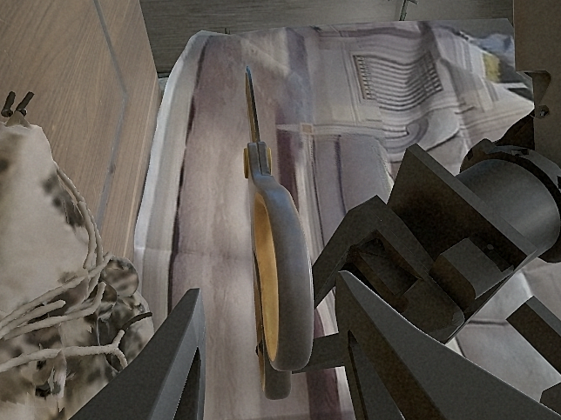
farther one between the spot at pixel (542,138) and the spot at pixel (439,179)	the spot at pixel (542,138)
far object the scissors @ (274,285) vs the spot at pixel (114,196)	the spot at pixel (114,196)
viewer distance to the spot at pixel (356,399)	10.1cm
